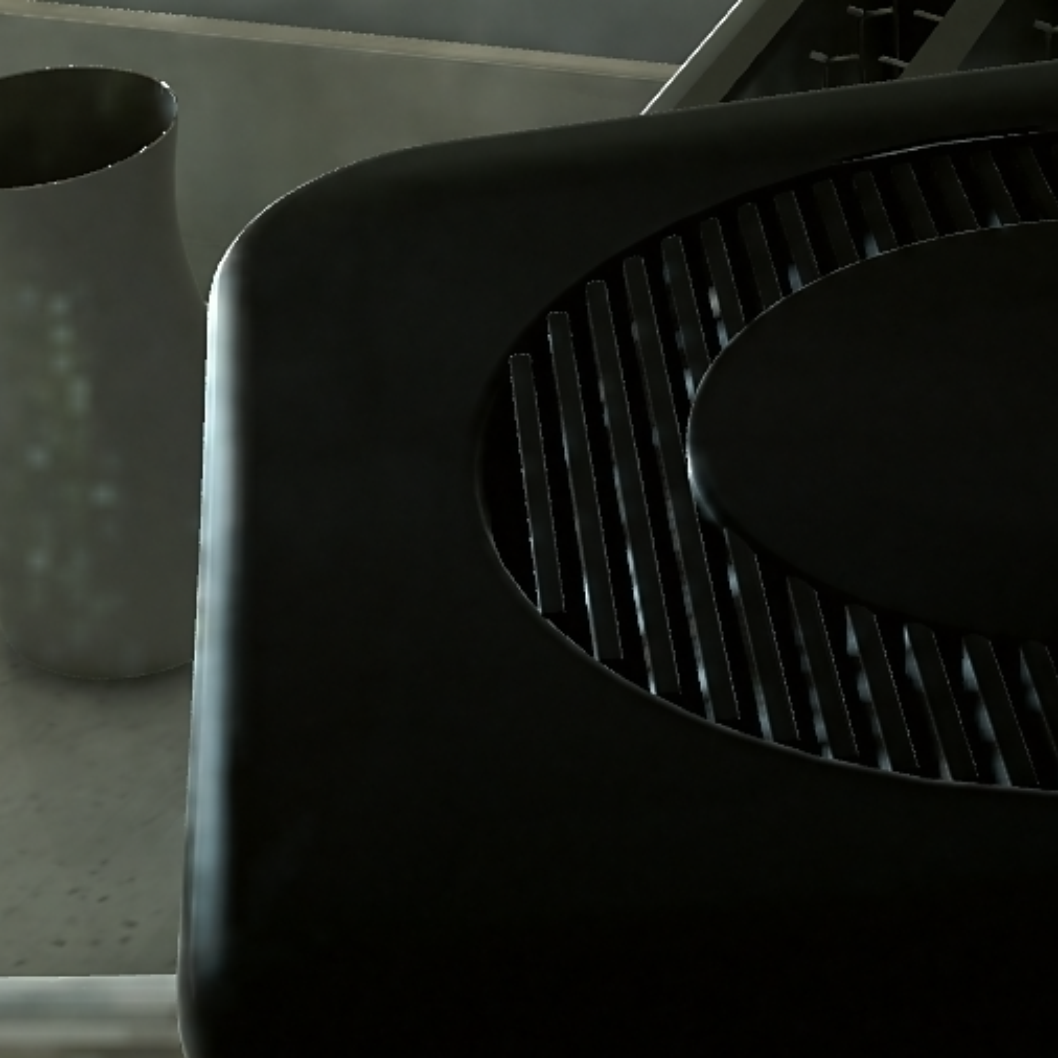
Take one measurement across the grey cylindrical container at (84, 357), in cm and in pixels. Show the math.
Real size ≈ 17.6 cm
Edge pixels: (16, 73), (160, 671)
Size in pixels = √((160 − 16)² + (671 − 73)²) = 615 px
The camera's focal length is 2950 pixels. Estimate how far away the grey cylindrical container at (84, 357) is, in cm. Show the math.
Depth = focal length × real size / size in pixels = 2950 × 17.6 / 615 = 84.4 cm
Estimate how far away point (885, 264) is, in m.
0.30
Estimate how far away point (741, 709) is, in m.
0.25
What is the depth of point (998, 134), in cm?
32.6
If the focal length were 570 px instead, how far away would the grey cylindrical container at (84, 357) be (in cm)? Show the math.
Depth = focal length × real size / size in pixels = 570 × 17.6 / 615 = 16.3 cm
